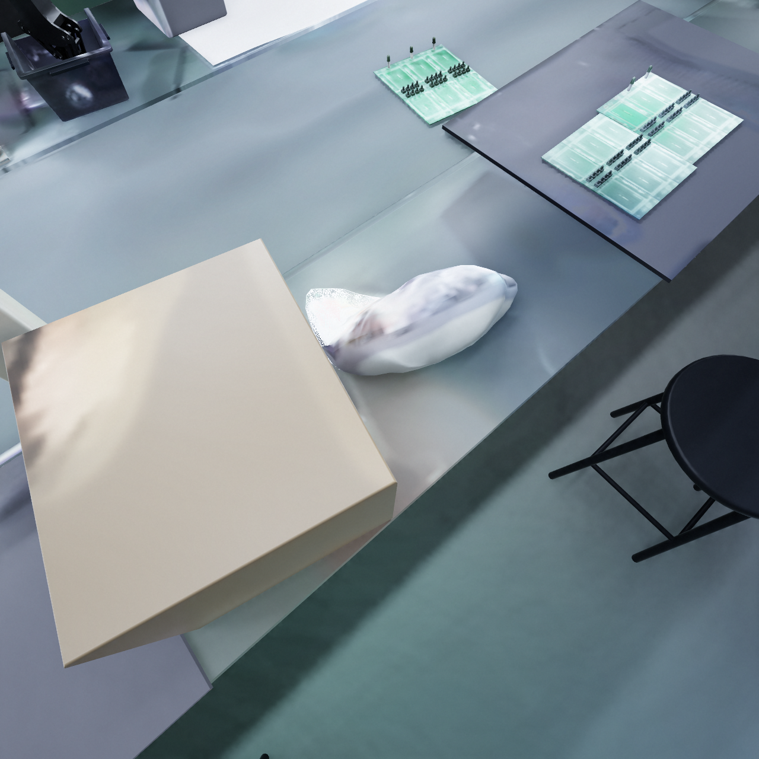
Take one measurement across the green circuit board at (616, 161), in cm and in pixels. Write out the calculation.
True size ~ 15.6 cm
Edges: (572, 133), (668, 194)
Size in pixels = sqrt((668 - 572)**2 + (194 - 133)**2) = 114 px
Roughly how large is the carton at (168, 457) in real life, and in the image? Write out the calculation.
True size ~ 18.8 cm
Edges: (33, 512), (344, 387)
Size in pixels = sqrt((344 - 33)**2 + (512 - 387)**2) = 335 px
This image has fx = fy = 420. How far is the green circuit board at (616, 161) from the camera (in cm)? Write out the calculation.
Depth = focal length * true size / size in pixels = 420 * 15.6 / 114 = 57.5 cm
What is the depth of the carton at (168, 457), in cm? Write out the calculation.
Depth = focal length * true size / size in pixels = 420 * 18.8 / 335 = 23.6 cm
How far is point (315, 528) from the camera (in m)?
0.235
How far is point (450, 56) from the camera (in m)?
0.704
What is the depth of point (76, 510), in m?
0.239
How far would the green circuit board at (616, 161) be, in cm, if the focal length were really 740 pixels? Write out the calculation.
Depth = focal length * true size / size in pixels = 740 * 15.6 / 114 = 101.3 cm
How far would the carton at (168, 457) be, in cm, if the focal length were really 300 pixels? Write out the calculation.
Depth = focal length * true size / size in pixels = 300 * 18.8 / 335 = 16.8 cm
